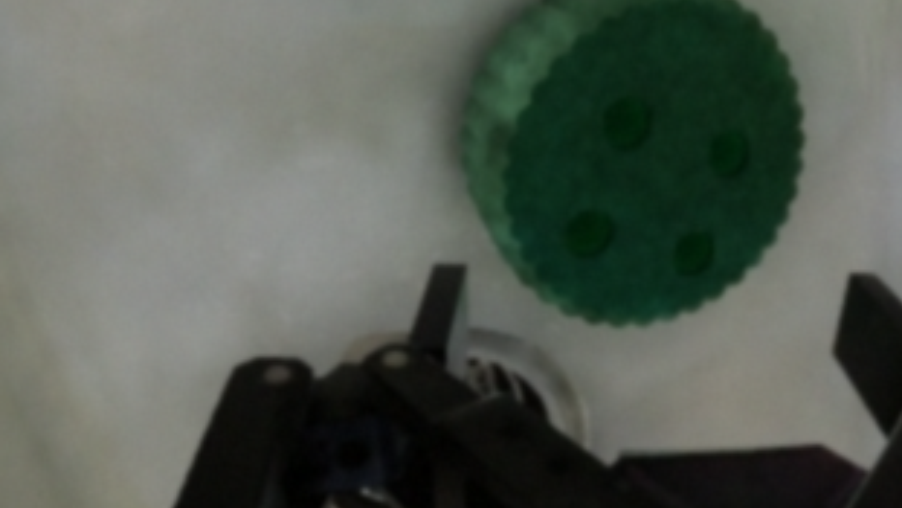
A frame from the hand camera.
left or right of the jaws: the spot at pixel [900, 4]
right
Would the hand remain short of the green scalloped disc following a 2 inches forward move along its axis? Return a boolean.
false
Please report the left/right offset of the spot at pixel [137, 338] from the gripper. Roughly is fine.
6 inches to the left
